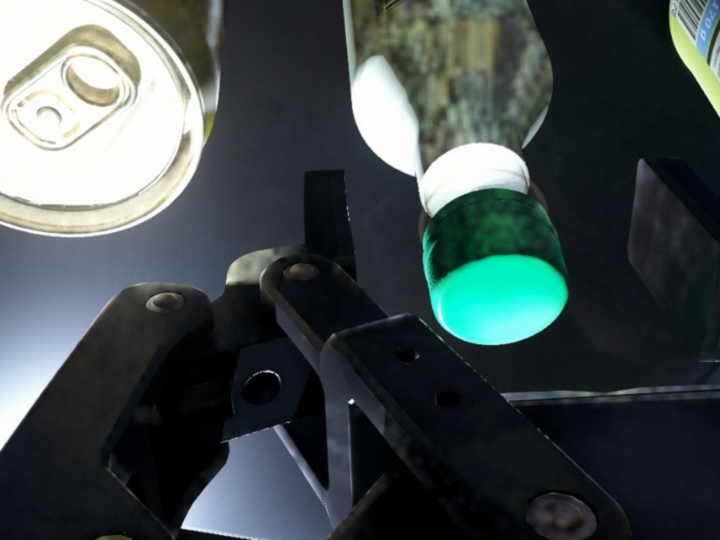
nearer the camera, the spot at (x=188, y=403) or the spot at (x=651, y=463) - the spot at (x=651, y=463)
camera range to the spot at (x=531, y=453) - 0.084 m
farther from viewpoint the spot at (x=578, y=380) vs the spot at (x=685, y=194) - the spot at (x=578, y=380)
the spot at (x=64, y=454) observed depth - 0.092 m
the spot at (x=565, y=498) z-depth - 0.079 m
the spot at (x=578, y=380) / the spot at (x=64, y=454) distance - 0.378 m
